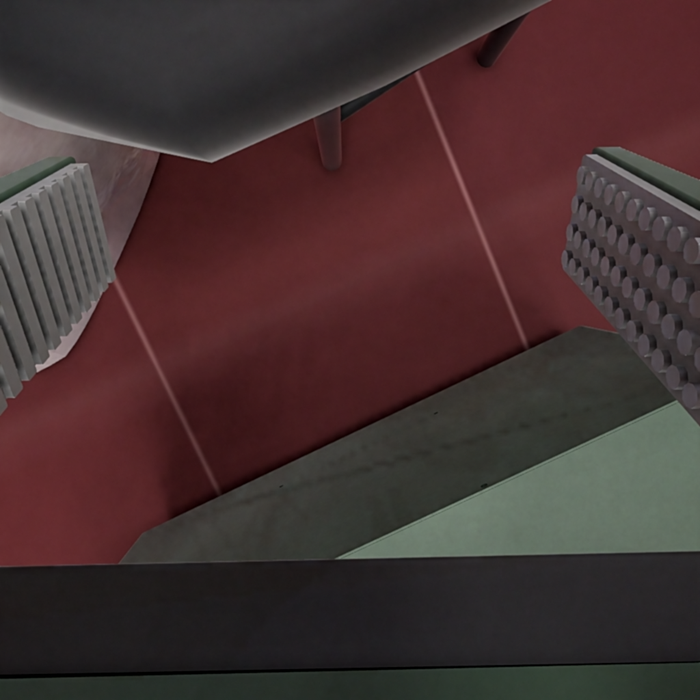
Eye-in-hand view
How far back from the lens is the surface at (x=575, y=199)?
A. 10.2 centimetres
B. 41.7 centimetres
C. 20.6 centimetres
A. 10.2 centimetres

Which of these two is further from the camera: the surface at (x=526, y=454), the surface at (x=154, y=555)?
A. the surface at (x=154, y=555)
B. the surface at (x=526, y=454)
A. the surface at (x=154, y=555)

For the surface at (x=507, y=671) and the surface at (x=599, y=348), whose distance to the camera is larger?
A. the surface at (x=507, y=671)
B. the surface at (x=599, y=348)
B. the surface at (x=599, y=348)

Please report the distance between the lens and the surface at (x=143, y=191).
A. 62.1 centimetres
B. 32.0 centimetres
A. 62.1 centimetres

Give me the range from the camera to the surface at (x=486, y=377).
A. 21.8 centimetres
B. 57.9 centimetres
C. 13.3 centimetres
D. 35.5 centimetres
B. 57.9 centimetres

